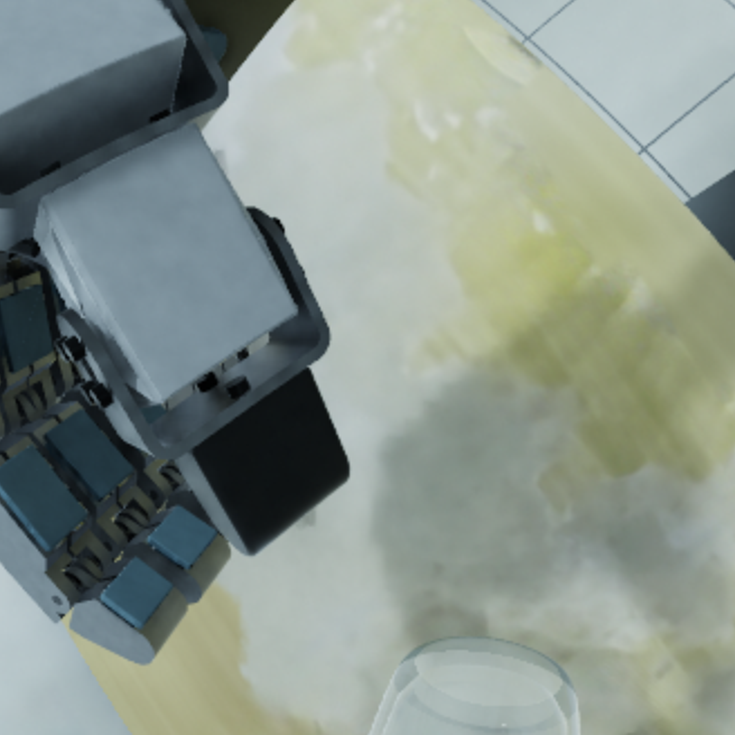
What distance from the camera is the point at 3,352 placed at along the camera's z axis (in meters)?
0.214

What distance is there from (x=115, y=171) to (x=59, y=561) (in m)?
0.149

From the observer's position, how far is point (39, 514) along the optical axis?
0.197m

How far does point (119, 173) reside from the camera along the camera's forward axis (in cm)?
9.6

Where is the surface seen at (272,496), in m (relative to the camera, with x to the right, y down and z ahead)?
(-0.016, 0.021, 0.113)

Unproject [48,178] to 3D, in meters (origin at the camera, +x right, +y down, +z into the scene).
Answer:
(-0.045, -0.027, 0.090)

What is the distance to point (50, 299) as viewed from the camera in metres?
0.238

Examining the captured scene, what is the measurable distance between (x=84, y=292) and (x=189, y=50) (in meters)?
0.042

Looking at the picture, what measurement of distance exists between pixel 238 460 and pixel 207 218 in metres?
0.037

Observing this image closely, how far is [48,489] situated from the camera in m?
0.205

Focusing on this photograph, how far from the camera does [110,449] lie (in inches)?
9.41

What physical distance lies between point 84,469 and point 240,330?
0.487 feet

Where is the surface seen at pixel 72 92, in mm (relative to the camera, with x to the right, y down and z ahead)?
(-43, -40, 90)

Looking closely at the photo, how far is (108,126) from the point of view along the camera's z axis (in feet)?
0.342

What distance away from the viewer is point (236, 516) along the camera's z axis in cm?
10.9

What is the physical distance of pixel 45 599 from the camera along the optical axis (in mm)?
198
